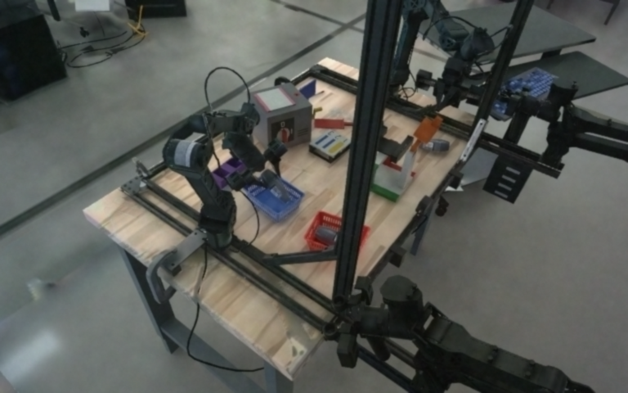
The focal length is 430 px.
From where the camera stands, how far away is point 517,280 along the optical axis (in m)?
2.142

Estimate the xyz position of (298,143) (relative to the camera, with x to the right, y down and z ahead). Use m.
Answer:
(-0.053, -0.183, 1.485)

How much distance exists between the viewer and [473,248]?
2275 mm

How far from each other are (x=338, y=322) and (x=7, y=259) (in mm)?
1911

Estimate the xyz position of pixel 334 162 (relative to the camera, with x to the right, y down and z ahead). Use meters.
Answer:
(0.067, -0.114, 1.435)

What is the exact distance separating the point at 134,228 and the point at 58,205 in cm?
149.4

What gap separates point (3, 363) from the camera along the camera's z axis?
1750 mm

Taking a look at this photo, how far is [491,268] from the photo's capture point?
7.182 feet

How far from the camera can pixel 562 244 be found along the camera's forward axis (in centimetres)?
232.0

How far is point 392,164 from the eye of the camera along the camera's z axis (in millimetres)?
1414

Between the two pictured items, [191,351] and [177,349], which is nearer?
[191,351]

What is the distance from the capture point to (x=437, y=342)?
29.61 inches

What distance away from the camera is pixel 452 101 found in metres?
1.185

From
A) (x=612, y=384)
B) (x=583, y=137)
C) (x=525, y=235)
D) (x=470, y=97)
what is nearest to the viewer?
(x=470, y=97)

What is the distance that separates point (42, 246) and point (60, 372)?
2.382 ft

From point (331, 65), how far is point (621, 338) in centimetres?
179.9

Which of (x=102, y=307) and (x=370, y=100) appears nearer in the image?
(x=370, y=100)
